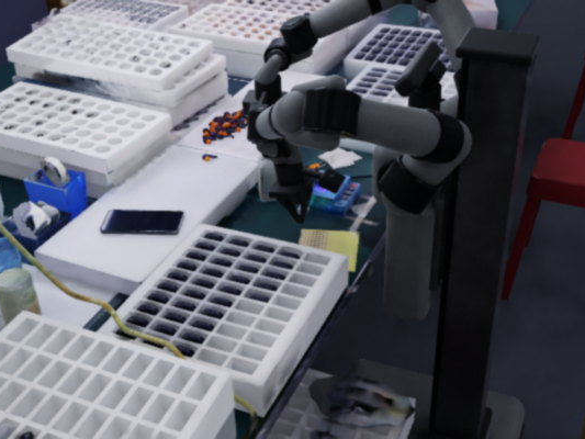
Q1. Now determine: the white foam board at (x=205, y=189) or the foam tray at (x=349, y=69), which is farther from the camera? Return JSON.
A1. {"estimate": "foam tray"}

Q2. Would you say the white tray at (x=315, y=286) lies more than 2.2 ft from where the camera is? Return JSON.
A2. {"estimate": true}

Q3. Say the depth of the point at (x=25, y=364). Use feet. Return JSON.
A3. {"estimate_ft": 3.8}

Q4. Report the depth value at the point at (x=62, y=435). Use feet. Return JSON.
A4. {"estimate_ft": 3.5}

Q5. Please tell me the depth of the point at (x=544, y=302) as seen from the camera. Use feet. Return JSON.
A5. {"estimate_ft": 8.9}

